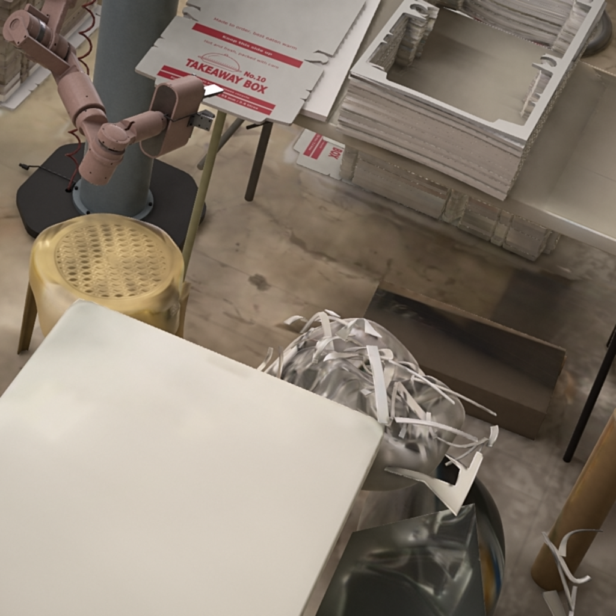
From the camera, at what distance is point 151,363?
261.4 cm

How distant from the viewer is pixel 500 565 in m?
2.919

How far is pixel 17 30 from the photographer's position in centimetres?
277.5

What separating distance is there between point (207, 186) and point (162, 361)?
989 millimetres

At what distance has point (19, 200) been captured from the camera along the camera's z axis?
3.884 meters

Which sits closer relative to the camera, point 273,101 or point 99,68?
point 273,101

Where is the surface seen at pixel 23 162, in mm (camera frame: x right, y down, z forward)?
(-766, -391, 4049)

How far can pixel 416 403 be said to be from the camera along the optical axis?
2775mm

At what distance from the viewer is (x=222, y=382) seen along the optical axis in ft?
8.578

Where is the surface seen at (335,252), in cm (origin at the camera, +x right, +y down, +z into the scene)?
(7.5, -14.9, 404.0)

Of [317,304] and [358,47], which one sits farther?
[317,304]

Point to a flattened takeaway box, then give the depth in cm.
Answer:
(326, 160), 431.1 cm

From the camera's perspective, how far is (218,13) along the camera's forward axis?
338.0 cm

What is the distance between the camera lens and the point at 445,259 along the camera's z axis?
13.479 ft

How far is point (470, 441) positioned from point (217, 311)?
28.04 inches

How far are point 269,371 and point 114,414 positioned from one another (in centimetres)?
38.7

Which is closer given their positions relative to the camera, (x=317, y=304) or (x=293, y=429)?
(x=293, y=429)

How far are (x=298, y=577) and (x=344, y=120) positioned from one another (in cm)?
115.6
